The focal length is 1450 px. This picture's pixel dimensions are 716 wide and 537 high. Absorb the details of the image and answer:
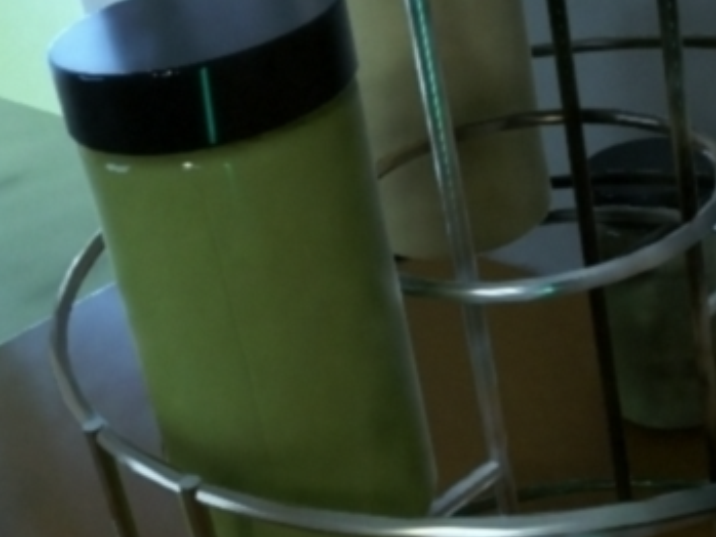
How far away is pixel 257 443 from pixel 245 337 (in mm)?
18

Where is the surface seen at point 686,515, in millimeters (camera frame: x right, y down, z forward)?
(41, 31, 186)

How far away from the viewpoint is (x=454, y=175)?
227mm

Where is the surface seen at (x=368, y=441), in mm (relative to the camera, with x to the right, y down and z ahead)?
(1, 26, 219)

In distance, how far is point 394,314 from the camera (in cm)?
22.0

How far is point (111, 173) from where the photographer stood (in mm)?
199

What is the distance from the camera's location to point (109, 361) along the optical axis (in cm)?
59.5

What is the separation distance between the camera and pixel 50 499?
515 mm

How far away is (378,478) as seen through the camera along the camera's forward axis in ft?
0.728

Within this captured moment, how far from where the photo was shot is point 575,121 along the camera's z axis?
0.937ft

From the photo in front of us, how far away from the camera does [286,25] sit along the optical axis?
193mm

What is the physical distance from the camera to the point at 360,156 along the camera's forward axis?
20.7cm

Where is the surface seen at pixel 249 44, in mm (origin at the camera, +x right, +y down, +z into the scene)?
(-14, -30, 189)

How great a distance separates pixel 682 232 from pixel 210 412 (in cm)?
8.2

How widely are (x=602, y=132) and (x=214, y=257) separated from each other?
1.176 feet
